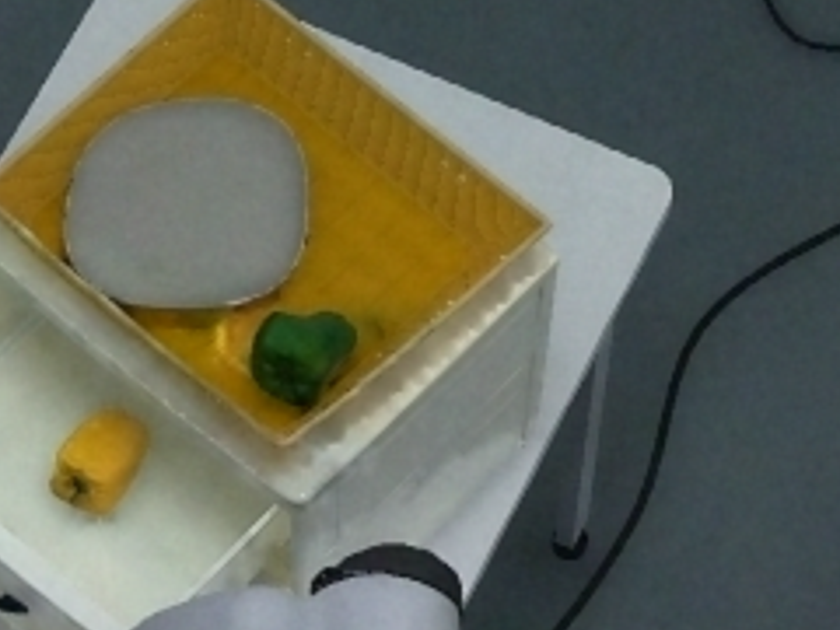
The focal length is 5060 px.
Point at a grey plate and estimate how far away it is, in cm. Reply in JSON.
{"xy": [159, 187], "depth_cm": 452.3}
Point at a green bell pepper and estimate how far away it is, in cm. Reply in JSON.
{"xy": [302, 348], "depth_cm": 435.6}
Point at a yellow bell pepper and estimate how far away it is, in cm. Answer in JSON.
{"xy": [85, 470], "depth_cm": 451.1}
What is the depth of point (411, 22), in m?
5.905
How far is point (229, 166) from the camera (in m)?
4.533
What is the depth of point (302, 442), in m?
4.405
